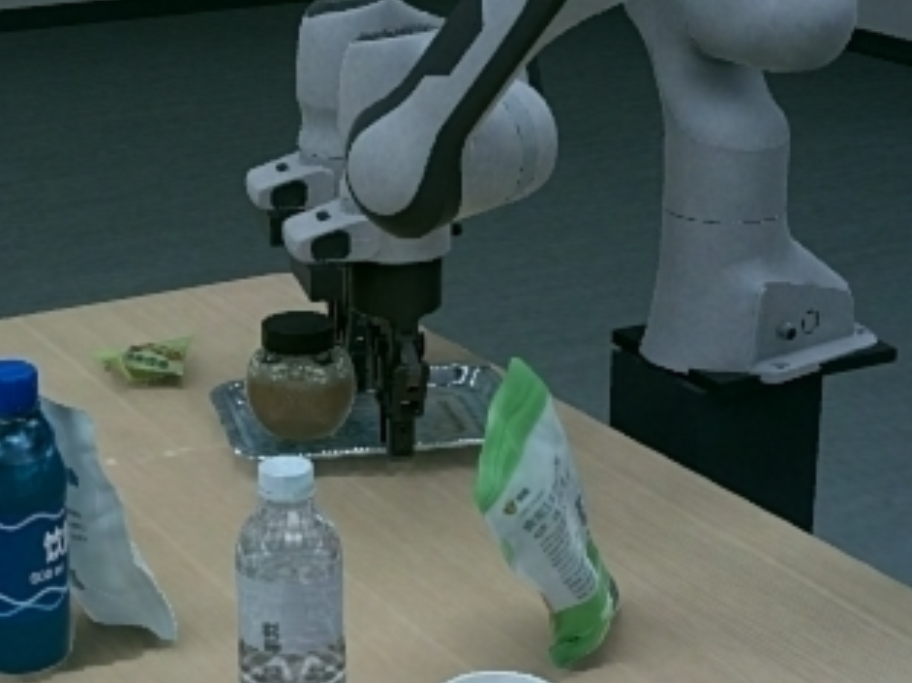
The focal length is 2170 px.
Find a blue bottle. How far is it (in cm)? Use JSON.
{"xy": [4, 585], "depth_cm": 140.7}
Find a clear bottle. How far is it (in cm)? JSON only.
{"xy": [288, 597], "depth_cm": 119.9}
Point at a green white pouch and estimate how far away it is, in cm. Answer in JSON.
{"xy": [532, 469], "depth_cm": 139.6}
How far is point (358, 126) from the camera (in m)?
1.558
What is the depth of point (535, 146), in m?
1.603
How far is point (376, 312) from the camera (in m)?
1.703
